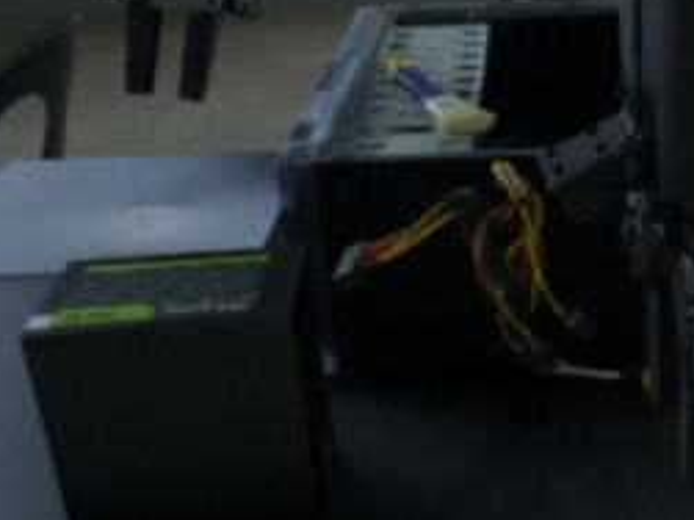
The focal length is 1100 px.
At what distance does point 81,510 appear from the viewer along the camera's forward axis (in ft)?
2.297

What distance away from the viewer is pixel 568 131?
1171 millimetres

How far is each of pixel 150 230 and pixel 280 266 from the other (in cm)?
45.8

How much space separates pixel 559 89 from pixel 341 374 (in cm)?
45.8

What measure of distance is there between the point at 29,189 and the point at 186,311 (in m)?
0.651

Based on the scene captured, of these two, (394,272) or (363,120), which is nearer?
(394,272)

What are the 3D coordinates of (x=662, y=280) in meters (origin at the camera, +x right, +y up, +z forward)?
(0.122, -0.009, 0.418)

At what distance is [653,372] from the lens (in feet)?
1.421

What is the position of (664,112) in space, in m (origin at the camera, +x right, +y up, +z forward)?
(0.096, 0.045, 0.325)

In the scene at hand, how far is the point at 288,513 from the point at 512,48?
0.614 metres

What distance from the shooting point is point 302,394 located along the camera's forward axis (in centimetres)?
65.8

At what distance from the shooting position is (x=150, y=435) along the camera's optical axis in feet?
2.207

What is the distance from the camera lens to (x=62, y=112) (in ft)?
5.910

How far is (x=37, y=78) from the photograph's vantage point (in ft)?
5.529

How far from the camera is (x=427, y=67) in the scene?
984 millimetres

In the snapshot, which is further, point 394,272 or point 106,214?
point 106,214

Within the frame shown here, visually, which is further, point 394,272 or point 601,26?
point 601,26
